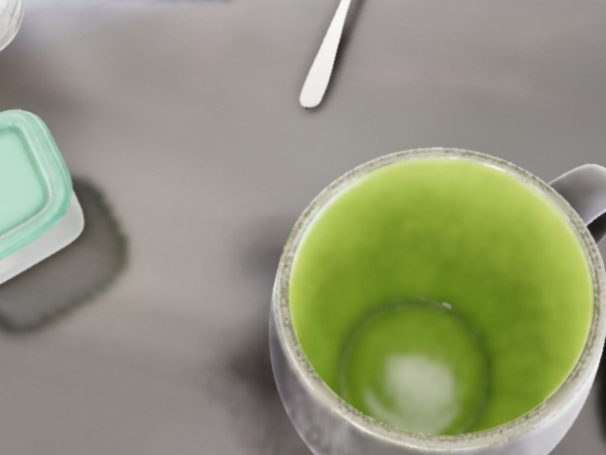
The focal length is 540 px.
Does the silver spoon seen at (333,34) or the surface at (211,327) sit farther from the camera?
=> The silver spoon seen at (333,34) is deeper.
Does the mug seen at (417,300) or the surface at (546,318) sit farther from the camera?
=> The mug seen at (417,300) is deeper.
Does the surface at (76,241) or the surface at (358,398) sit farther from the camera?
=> The surface at (76,241) is deeper.
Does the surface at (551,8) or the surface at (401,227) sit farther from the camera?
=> The surface at (551,8) is deeper.
